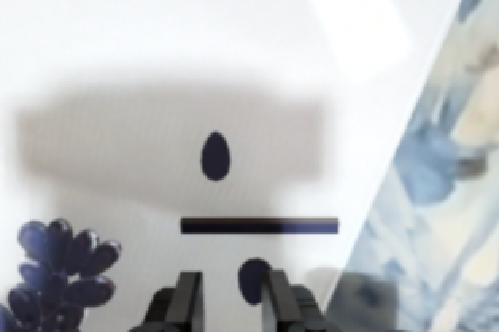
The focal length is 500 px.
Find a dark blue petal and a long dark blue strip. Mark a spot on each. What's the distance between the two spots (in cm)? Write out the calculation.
Dark blue petal: at (215, 151), depth ~ 15.8 cm
Long dark blue strip: at (210, 223), depth ~ 16.2 cm
Gap across the image ~ 2.3 cm
Depth gap = 16.2 - 15.8 = 0.4 cm
Total distance = sqrt(gap across the image**2 + depth gap**2) = sqrt(2.3**2 + 0.4**2) = 2.3 cm
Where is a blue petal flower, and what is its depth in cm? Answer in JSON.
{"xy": [48, 277], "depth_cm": 16.6}
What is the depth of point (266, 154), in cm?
16.3
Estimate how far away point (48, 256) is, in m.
0.17
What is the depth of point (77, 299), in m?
0.17
